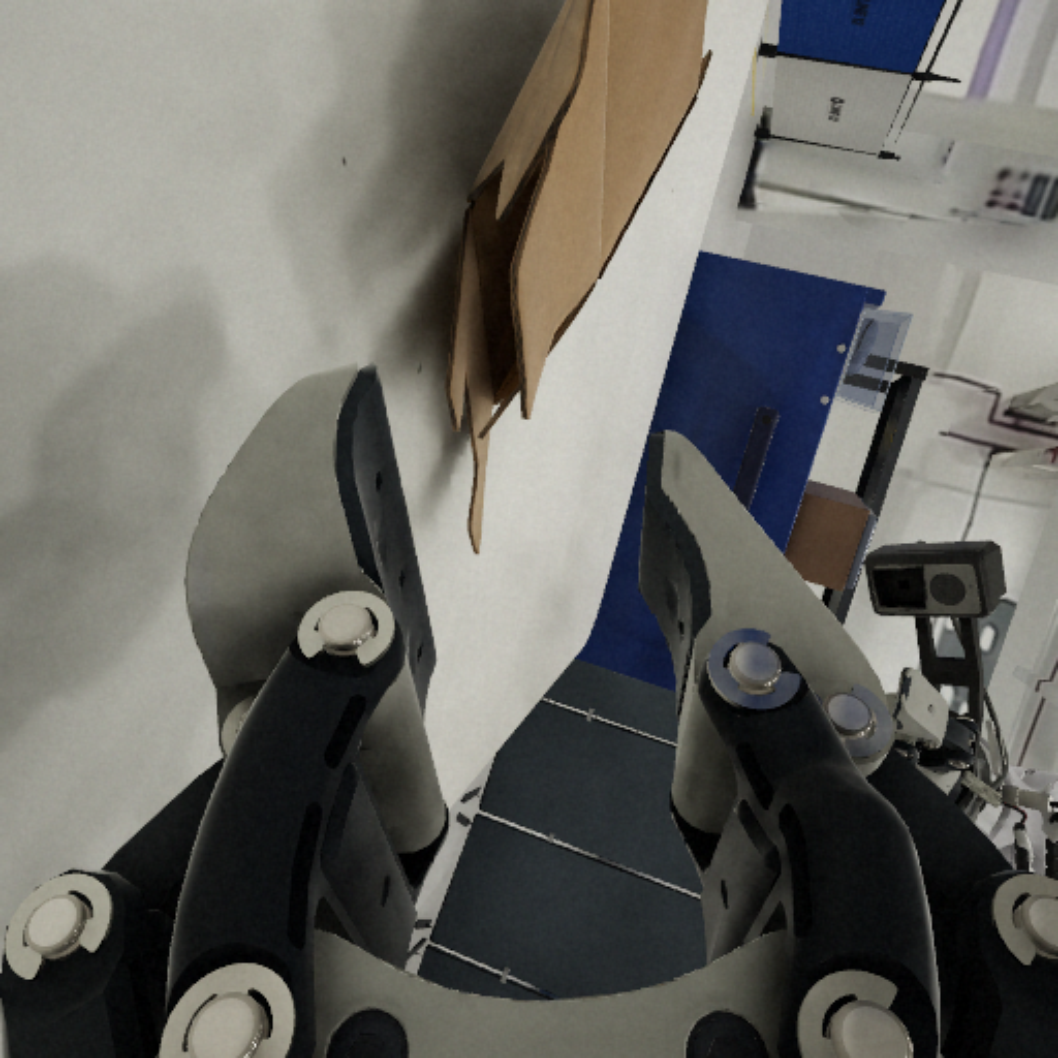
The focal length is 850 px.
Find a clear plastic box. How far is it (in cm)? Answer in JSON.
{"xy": [862, 372], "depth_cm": 75.4}
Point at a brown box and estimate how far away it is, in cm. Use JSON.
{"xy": [825, 507], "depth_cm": 80.3}
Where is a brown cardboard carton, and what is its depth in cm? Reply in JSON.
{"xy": [558, 184], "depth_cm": 15.1}
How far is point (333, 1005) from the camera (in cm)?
6.3
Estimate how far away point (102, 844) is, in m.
0.14
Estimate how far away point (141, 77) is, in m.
0.10
